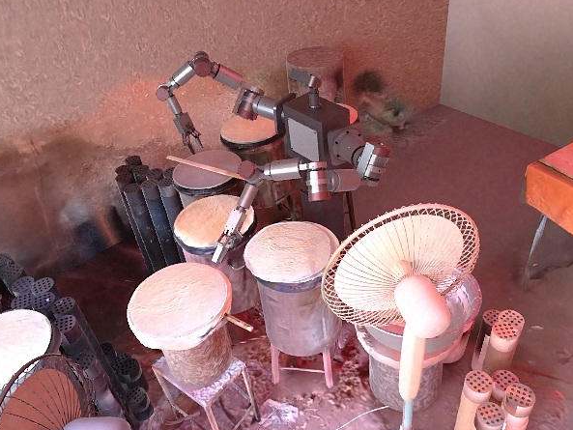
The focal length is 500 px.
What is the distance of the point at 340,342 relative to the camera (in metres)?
2.652

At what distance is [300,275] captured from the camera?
2007 mm

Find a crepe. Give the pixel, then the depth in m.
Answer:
[186, 305], 1.877 m

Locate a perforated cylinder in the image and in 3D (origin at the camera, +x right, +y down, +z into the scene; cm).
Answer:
(484, 422), at (72.6, 76.1, 181.8)

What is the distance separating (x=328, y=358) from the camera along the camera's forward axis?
7.744 feet

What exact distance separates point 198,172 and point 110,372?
1.105m

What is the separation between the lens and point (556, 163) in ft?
8.068

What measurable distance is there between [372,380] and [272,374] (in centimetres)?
50.6

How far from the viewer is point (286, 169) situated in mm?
1763

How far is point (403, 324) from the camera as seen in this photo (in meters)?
2.100

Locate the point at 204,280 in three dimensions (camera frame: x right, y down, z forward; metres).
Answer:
(-0.327, 0.261, 1.971)

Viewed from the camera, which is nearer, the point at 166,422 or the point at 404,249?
the point at 404,249

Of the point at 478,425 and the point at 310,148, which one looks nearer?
the point at 478,425

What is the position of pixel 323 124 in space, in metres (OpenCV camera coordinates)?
(0.154, -0.382, 2.095)

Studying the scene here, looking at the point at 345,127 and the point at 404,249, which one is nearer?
the point at 404,249

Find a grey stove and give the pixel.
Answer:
[309,333]

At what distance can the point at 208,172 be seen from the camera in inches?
105.07

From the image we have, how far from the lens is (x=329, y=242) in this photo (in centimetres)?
214.6

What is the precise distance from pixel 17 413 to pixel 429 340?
1377 mm

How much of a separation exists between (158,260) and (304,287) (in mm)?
1414
